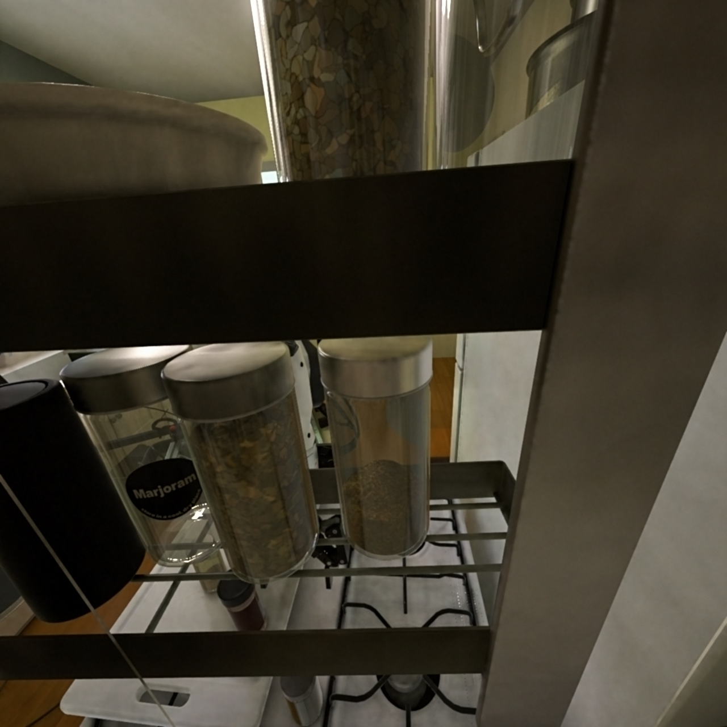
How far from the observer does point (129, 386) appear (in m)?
0.109

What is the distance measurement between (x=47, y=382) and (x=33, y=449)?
0.027 m

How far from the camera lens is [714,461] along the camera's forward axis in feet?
0.620

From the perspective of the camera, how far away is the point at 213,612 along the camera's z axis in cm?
52.8

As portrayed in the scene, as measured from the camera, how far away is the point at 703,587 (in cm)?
19.9

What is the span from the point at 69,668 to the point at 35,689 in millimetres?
1949

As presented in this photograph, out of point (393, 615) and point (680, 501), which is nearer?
point (680, 501)

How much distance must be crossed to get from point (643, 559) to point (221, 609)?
602 millimetres

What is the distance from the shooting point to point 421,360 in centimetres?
10.6

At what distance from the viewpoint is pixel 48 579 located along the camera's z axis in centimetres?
11.7

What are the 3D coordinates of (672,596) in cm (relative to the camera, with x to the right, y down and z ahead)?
(21.9, 16.5, 22.2)

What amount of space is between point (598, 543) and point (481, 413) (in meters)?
0.647

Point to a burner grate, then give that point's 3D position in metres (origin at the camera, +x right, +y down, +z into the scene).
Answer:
(461, 612), at (0.160, 0.408, 0.513)

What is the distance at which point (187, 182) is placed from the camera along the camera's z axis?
0.070 meters

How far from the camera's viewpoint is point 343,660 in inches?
4.22

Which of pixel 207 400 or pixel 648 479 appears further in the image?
pixel 207 400

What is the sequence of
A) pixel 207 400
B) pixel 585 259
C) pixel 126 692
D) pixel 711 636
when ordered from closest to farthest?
pixel 585 259 < pixel 207 400 < pixel 711 636 < pixel 126 692

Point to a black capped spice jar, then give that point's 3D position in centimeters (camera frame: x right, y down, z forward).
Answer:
(251, 615), at (-16.7, 37.5, 46.7)

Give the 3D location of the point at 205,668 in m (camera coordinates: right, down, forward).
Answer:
(-0.056, 0.108, 0.111)
